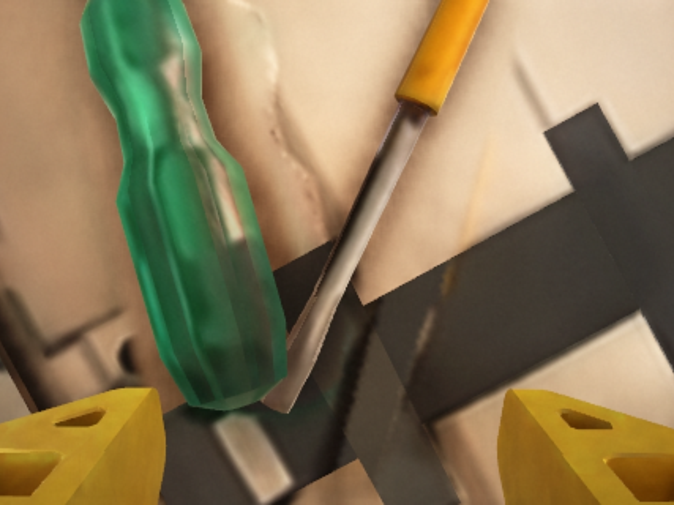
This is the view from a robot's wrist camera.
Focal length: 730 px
Input: Can you estimate how far the yellow-sleeved screwdriver shaft near [447, 21] is from the surface at [177, 188] (cm)? Use a full sentence.
Output: The surface at [177, 188] and the yellow-sleeved screwdriver shaft near [447, 21] sit about 6.5 cm from each other.
Input: I'm trying to figure out if the surface at [501, 471] or the yellow-sleeved screwdriver shaft near [447, 21] is closer to the camera. Which? Use a full sentence.
Output: In this photo, of the surface at [501, 471] and the yellow-sleeved screwdriver shaft near [447, 21], the one closer to the camera is the surface at [501, 471].
Input: Is distance camera to the surface at [183, 104] smaller than 32 cm? (Y/N)
Output: Y
Input: How far away does the green-handled screwdriver near [221, 267] sit from the point where this was shot (cm)? Use a full sentence.
Output: The green-handled screwdriver near [221, 267] appears at a camera distance of 13.2 cm.
Input: Taking 7 cm as the threshold, is the surface at [177, 188] beyond it from the camera? (Y/N)
Output: Y
